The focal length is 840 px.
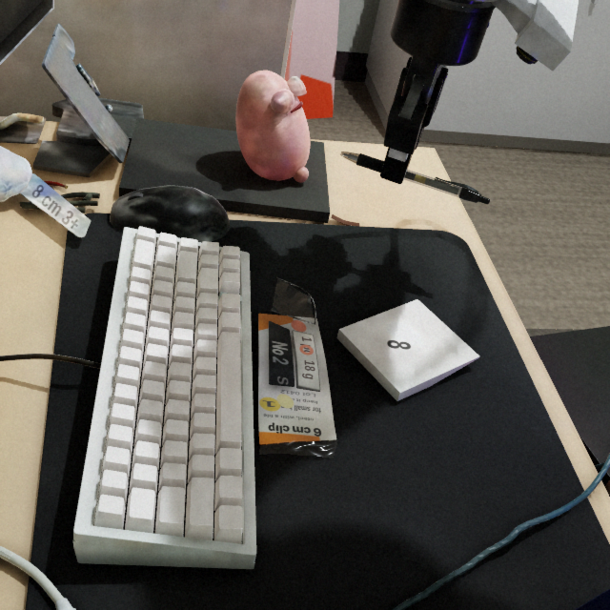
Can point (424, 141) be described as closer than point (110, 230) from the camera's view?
No

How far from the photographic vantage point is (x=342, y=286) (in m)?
0.797

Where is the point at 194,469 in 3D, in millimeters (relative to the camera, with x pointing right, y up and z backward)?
(-74, -110, -565)

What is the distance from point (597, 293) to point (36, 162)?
167.0 cm

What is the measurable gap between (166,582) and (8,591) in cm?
9.6

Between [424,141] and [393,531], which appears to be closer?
[393,531]

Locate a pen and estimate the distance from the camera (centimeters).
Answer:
[417, 178], 77.4 centimeters

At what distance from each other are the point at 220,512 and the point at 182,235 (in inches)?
13.02

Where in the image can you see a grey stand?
(105,134)

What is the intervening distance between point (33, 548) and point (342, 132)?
2206mm

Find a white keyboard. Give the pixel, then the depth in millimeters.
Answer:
[169, 316], 670 millimeters

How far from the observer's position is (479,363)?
74.5cm

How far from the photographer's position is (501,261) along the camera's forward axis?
2217mm

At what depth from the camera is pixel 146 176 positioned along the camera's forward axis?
0.866m

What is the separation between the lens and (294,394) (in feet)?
2.204

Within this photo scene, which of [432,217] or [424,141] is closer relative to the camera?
[432,217]

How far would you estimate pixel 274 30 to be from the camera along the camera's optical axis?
3.381 feet

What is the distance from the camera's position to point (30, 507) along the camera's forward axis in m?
0.566

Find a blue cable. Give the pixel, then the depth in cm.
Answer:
(444, 579), 56.6 cm

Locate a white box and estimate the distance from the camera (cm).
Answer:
(391, 342), 72.7 cm

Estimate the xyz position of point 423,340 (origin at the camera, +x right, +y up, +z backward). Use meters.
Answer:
(0.103, -0.031, -0.736)

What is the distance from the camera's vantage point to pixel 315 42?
8.217 ft
